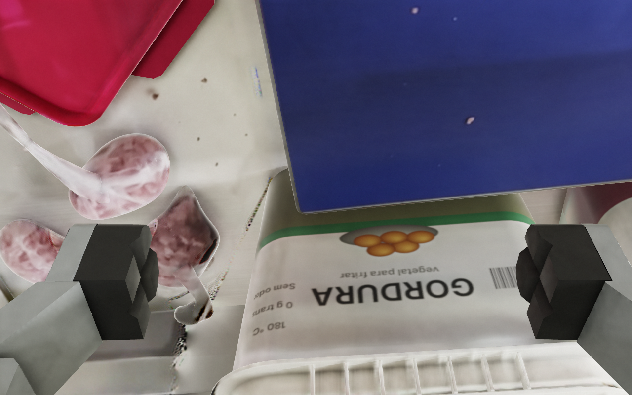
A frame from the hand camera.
Query: How far am I from the point at (x=603, y=165), measured at the fingertips? Don't use digits.
Result: thirty-nine centimetres
Query: What's the approach-axis offset to the point at (x=365, y=322) from the fingertips? Don't use digits.
Result: eighteen centimetres
Query: hmm, the point at (x=398, y=33)... left of my hand or right?
Result: right
Query: How much left-right adjustment before the fingers are lined up with the point at (x=365, y=322)? Don't use digits.
Result: right: three centimetres
Query: What forward distance along the approach axis separates the fingertips from the point at (x=398, y=33)? Don't use digits.
Result: twenty-seven centimetres
